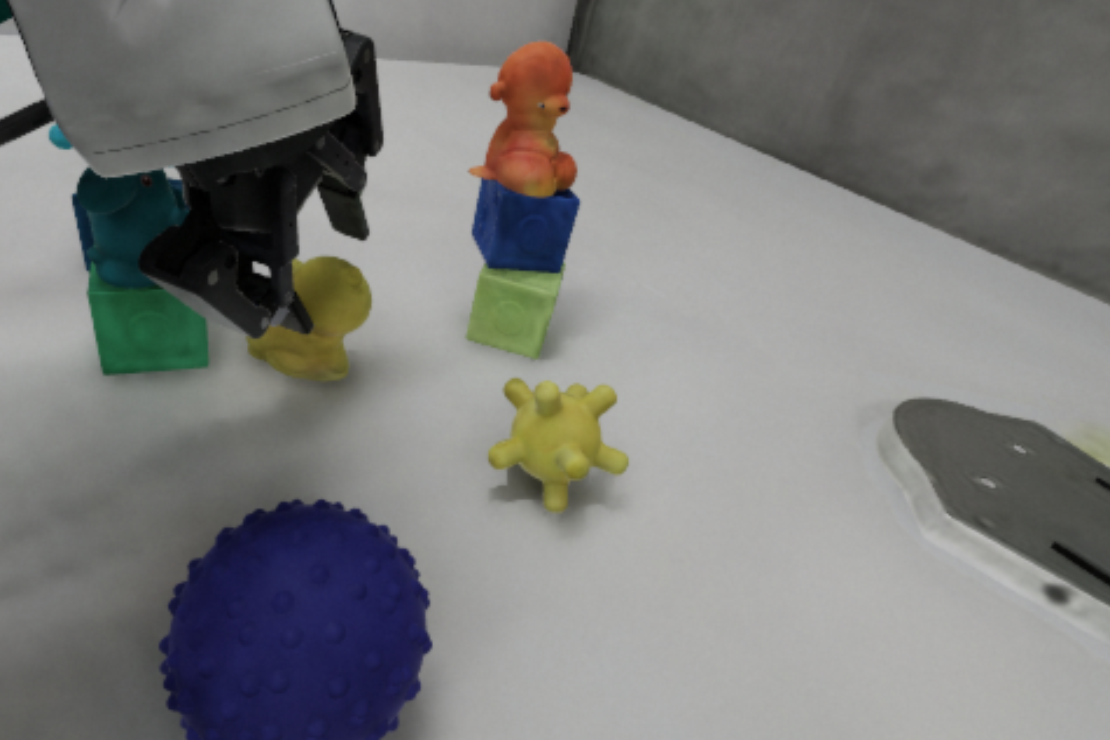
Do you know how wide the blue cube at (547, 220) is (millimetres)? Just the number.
50

